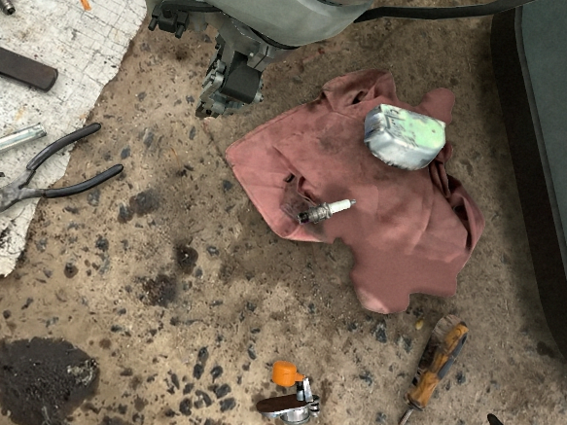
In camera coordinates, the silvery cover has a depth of 481 mm.
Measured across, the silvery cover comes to 92 mm.
